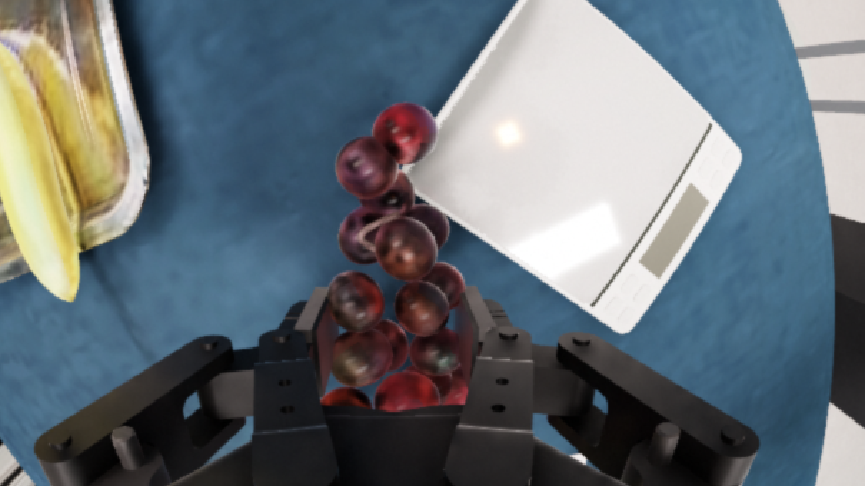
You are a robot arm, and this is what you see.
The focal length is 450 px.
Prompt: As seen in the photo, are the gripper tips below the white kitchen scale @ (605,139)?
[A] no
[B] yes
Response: B

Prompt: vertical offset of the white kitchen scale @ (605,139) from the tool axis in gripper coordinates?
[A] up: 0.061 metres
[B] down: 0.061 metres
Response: A

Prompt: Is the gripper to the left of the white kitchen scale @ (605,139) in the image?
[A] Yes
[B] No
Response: A

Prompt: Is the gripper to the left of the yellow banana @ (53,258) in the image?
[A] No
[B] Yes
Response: A

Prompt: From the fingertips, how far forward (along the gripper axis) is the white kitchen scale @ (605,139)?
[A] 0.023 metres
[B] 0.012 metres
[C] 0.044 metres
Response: A

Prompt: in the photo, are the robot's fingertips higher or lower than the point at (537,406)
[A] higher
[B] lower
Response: A

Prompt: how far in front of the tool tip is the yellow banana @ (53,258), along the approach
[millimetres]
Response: 7 millimetres

